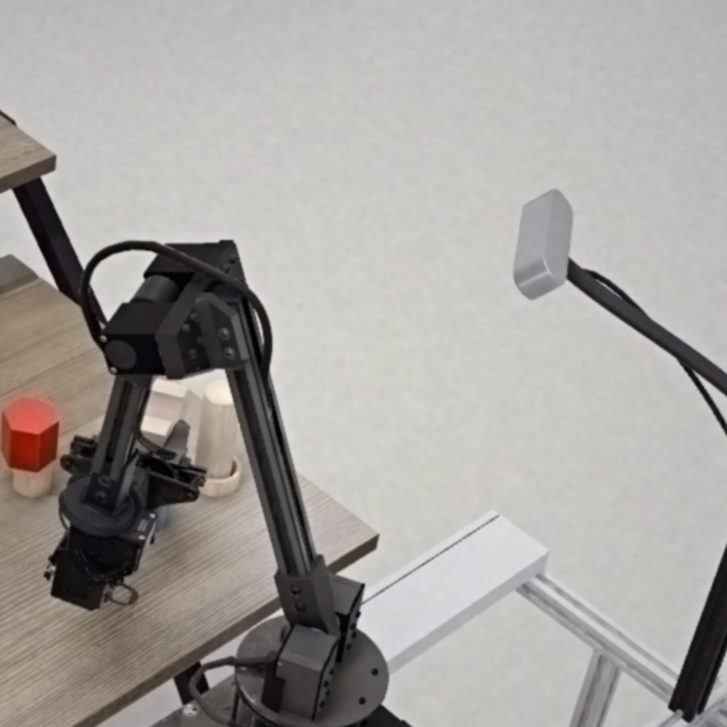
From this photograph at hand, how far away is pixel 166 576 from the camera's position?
4.965 feet

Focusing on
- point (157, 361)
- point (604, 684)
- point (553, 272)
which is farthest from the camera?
point (604, 684)

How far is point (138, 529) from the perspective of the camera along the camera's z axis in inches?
52.03

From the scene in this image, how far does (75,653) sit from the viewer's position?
1439 mm

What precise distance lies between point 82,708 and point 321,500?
0.951 feet

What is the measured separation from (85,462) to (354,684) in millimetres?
265

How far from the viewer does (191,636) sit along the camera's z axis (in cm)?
146.9

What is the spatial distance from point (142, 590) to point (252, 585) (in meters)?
0.083

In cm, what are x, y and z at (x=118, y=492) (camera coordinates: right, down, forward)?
(-15.6, 8.3, 130.2)

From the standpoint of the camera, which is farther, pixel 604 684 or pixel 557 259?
pixel 604 684

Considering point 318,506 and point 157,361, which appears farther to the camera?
point 318,506

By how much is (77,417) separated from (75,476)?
31.1 cm

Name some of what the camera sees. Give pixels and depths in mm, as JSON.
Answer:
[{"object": "red faceted block", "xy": [18, 448], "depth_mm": 1522}]

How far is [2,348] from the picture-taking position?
5.553ft

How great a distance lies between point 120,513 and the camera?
51.84 inches

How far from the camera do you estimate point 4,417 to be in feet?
4.991

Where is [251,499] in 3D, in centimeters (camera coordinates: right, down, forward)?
(-8.8, 10.6, 159.3)

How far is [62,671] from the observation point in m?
1.425
